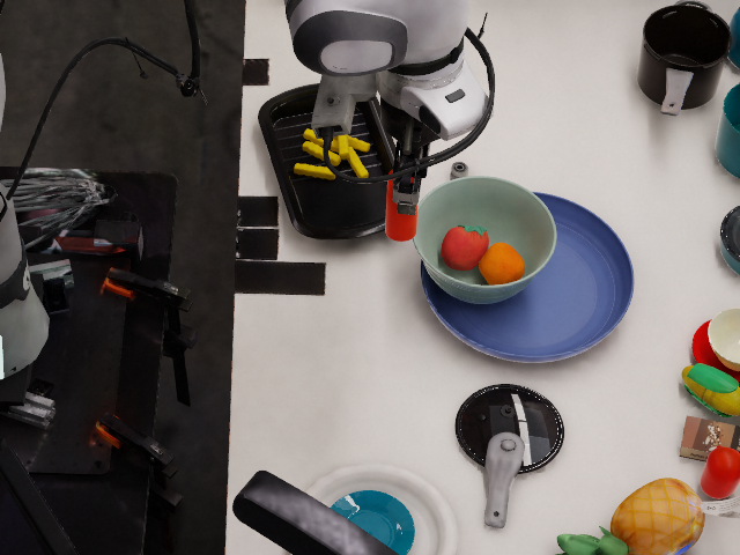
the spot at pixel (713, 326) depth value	2.09 m
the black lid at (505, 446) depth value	2.00 m
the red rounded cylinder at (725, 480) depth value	1.95 m
